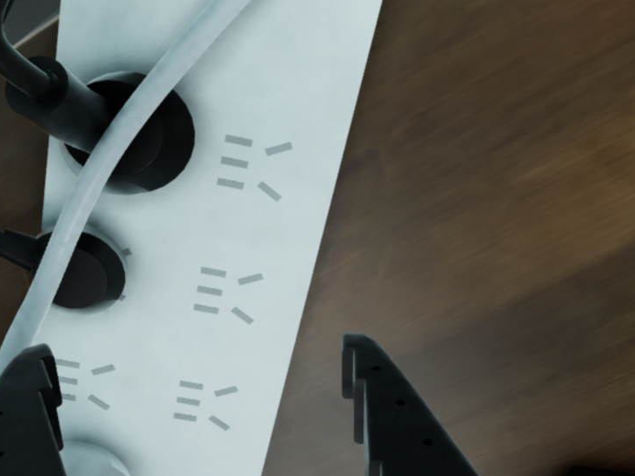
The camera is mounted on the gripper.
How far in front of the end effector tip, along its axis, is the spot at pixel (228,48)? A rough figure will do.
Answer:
About 0.06 m
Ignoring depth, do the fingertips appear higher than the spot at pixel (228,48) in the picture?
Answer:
No
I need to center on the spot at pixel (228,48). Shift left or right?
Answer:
Left
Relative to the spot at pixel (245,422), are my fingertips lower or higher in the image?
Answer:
Higher
